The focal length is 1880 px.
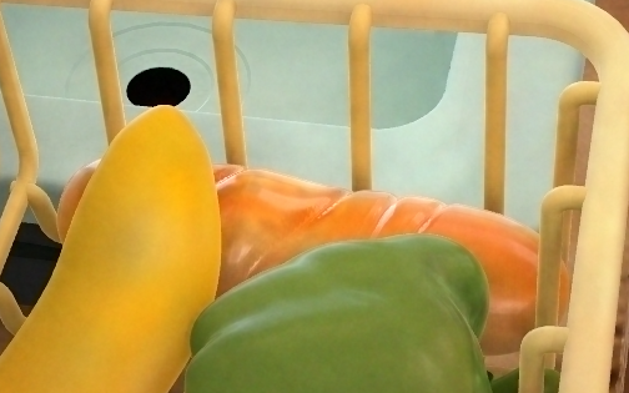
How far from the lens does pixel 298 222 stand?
35.4cm

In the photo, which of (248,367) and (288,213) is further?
(288,213)

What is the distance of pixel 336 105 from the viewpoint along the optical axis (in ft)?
1.627

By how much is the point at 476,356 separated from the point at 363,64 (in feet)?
0.225

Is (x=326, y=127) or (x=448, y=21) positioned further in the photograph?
(x=326, y=127)

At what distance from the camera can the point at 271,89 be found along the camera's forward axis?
502 millimetres

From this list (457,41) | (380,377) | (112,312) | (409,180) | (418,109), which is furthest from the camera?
(418,109)

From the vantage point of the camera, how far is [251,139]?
412 mm

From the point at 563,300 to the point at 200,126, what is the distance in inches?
4.15

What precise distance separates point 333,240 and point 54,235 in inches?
2.54

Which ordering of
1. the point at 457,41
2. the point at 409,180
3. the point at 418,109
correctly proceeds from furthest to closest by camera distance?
the point at 418,109
the point at 457,41
the point at 409,180

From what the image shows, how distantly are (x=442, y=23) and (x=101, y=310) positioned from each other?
83 mm

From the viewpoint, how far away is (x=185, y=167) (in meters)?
0.327

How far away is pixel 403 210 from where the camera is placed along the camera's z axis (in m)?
0.354

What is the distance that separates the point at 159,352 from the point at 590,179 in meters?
0.079

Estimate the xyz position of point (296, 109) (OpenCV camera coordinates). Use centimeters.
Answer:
(-0.5, -2.3, 49.6)

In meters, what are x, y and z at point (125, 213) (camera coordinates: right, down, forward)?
(-0.032, 0.003, 0.322)

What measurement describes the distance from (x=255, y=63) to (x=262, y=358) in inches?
8.40

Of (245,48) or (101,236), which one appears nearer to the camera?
(101,236)

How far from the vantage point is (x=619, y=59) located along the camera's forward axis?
0.330 m

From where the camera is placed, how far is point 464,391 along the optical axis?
30.0cm

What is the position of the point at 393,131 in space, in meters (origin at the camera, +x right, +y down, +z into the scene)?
(0.017, -0.014, 0.412)

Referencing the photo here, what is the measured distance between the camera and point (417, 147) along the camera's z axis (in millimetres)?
408
